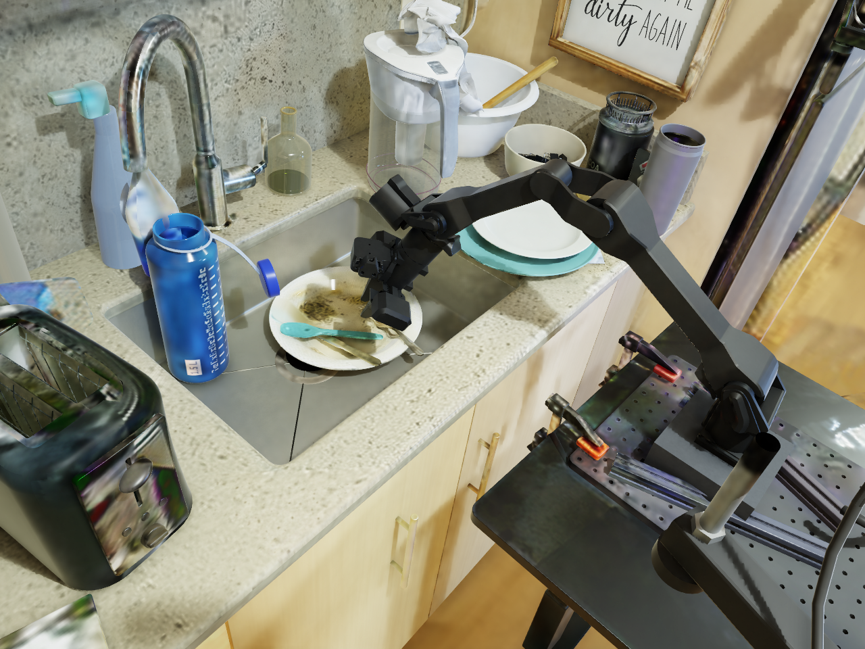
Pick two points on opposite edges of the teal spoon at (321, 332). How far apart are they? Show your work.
Real span ~ 17.8 cm
Edge pixels: (280, 328), (383, 338)
Apparent span = sqrt((383 - 280)**2 + (338 - 328)**2) = 103 px
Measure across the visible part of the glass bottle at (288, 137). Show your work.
Real span ~ 15.5 cm
Edge pixels: (287, 196), (290, 106)
Apparent span = sqrt((290 - 287)**2 + (196 - 106)**2) = 90 px
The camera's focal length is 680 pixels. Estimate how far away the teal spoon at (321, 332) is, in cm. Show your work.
Depth = focal length * real span / apparent span = 680 * 17.8 / 103 = 117.5 cm
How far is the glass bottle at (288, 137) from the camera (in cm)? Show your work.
Depth = focal length * real span / apparent span = 680 * 15.5 / 90 = 117.1 cm
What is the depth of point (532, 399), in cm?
125.8
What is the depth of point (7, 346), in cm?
68.9
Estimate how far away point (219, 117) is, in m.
1.140
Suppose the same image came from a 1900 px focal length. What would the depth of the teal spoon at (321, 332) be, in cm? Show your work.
Depth = focal length * real span / apparent span = 1900 * 17.8 / 103 = 328.3 cm
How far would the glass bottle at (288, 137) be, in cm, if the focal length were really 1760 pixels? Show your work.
Depth = focal length * real span / apparent span = 1760 * 15.5 / 90 = 303.1 cm
